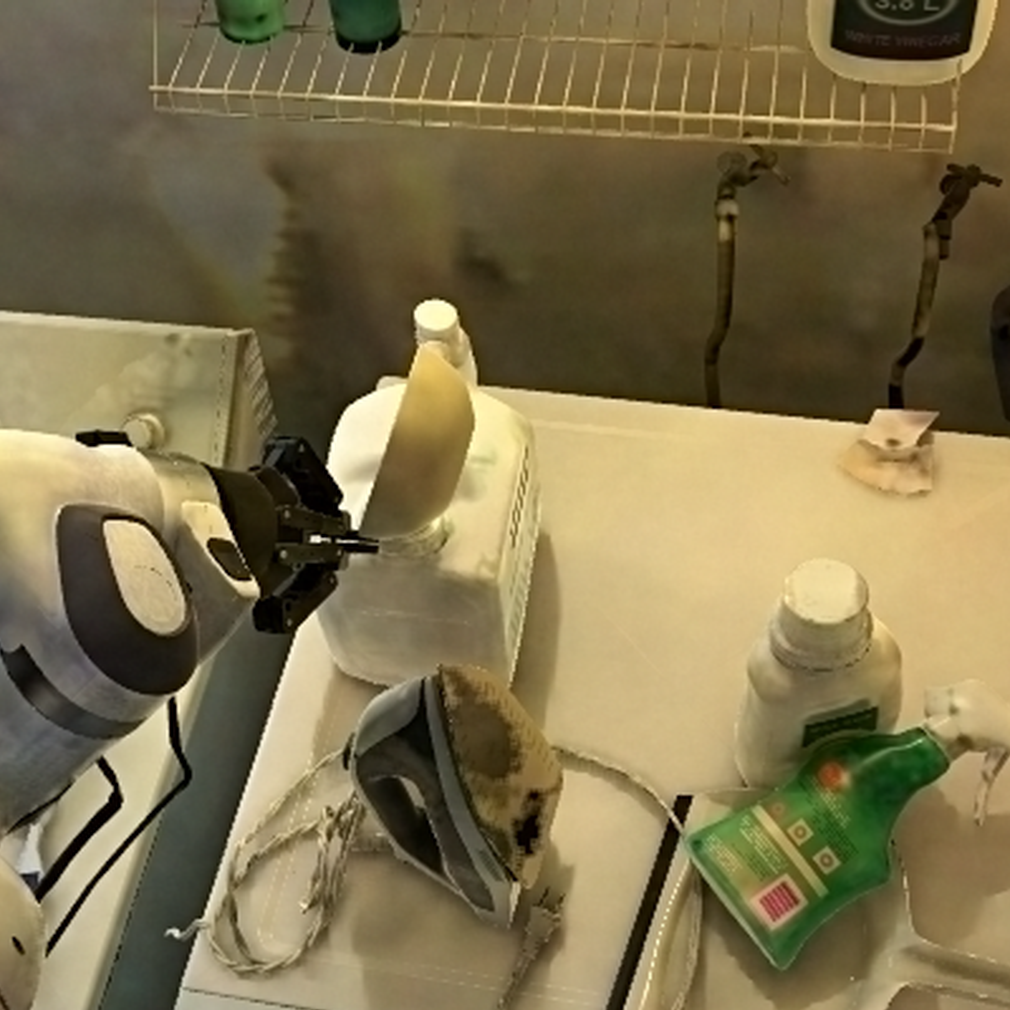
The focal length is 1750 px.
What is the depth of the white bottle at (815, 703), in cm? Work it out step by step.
Real size ≈ 12.4 cm
Edge pixels: (740, 711), (903, 695)
Apparent size = √((903 − 740)² + (711 − 695)²) = 164 px
Depth = focal length × real size / apparent size = 1750 × 12.4 / 164 = 132.3 cm
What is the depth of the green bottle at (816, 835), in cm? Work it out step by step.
Real size ≈ 19.7 cm
Edge pixels: (728, 908), (933, 740)
Apparent size = √((933 − 728)² + (908 − 740)²) = 265 px
Depth = focal length × real size / apparent size = 1750 × 19.7 / 265 = 130.1 cm
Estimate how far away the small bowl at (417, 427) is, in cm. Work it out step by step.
Real size ≈ 12.0 cm
Edge pixels: (397, 537), (454, 366)
Apparent size = √((454 − 397)² + (537 − 366)²) = 180 px
Depth = focal length × real size / apparent size = 1750 × 12.0 / 180 = 116.7 cm
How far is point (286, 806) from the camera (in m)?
1.430
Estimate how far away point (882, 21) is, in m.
1.438
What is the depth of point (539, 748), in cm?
131.5
